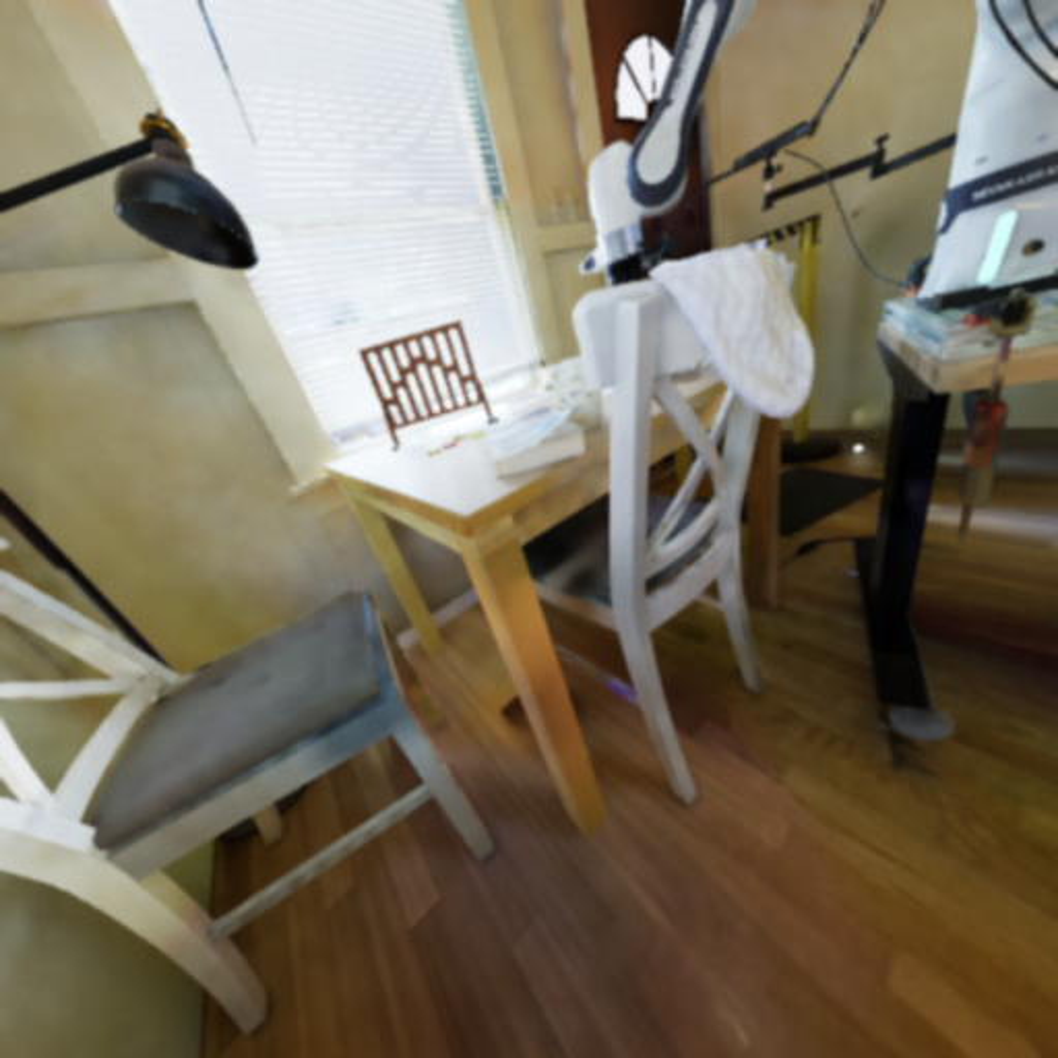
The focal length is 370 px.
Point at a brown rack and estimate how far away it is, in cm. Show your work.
Pixel: (428, 333)
Endpoints: (378, 399), (475, 368)
Size in pixels = √((475 - 378)² + (399 - 368)²) = 102 px
Real size ≈ 26.2 cm
Depth = focal length · real size / size in pixels = 370 · 26.2 / 102 = 95.0 cm
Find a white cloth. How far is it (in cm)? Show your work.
Pixel: (775, 377)
Endpoints: (708, 252), (807, 395)
Size in pixels = √((807 - 708)² + (395 - 252)²) = 174 px
Real size ≈ 19.3 cm
Depth = focal length · real size / size in pixels = 370 · 19.3 / 174 = 41.0 cm
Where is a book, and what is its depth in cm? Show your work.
Pixel: (521, 453)
Endpoints: (492, 455), (580, 427)
Size in pixels = √((580 - 492)² + (455 - 427)²) = 92 px
Real size ≈ 12.4 cm
Depth = focal length · real size / size in pixels = 370 · 12.4 / 92 = 49.9 cm
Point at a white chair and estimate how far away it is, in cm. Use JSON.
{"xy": [218, 747], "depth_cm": 52.1}
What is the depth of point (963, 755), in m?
0.70
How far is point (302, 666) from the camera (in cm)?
62.9
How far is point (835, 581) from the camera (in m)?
1.15
